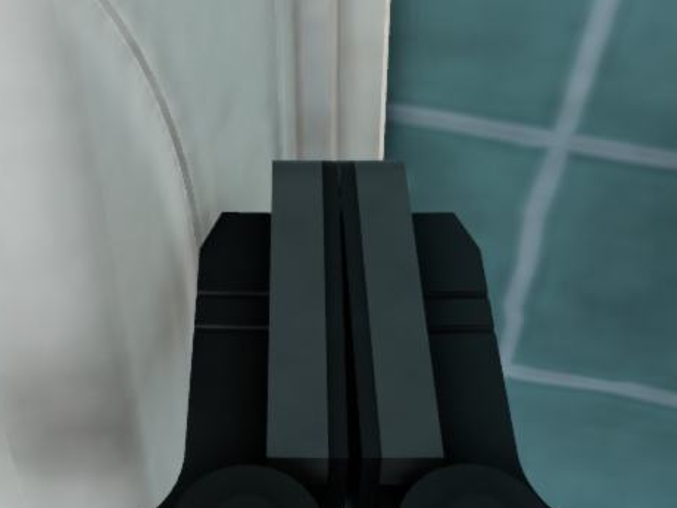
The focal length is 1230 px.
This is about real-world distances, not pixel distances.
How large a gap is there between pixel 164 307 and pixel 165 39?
3.0 centimetres

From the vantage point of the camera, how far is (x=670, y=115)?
154 mm

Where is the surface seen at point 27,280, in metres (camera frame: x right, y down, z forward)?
(-0.026, 0.002, 0.101)

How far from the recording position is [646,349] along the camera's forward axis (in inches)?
7.34

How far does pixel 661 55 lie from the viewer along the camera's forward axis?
0.482ft

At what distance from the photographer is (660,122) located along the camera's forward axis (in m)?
0.155

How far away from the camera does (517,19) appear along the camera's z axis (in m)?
0.146

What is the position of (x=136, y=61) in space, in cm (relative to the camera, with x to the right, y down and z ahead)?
(-1.7, -1.6, 9.9)

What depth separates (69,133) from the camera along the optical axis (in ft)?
0.300

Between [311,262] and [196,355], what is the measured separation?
1.4 centimetres

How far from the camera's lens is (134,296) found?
0.365ft

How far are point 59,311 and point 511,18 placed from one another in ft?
0.228

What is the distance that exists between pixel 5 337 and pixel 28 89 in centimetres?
2.8

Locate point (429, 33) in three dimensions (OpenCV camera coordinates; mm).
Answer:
(11, -27, 149)

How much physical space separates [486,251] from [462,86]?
0.030m

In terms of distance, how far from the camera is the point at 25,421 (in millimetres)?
115

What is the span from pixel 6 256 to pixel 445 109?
0.074 meters

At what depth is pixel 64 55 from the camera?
87 millimetres
